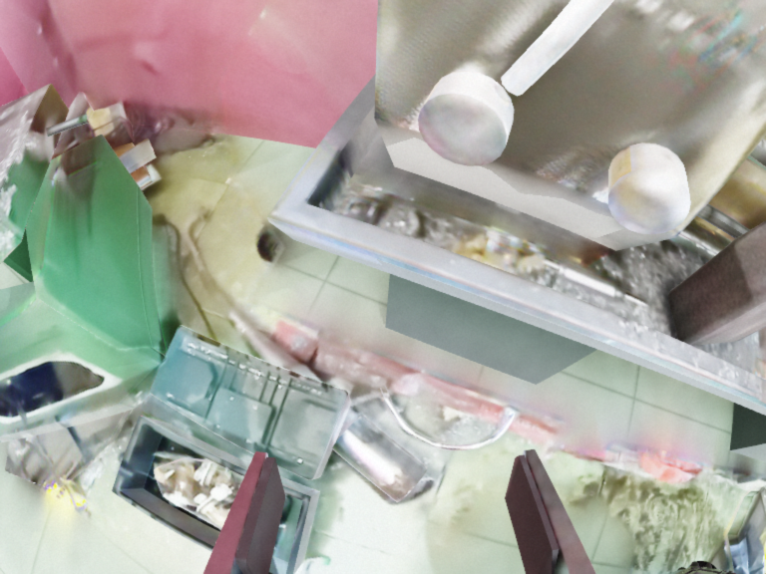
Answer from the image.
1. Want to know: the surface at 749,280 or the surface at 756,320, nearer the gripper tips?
surface at 749,280
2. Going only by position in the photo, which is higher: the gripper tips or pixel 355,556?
the gripper tips
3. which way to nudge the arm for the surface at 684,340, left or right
right
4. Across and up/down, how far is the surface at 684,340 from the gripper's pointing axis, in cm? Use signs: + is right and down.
(25.2, 3.1)
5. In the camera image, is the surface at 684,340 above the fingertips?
yes
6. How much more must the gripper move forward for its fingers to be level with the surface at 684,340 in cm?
13.4
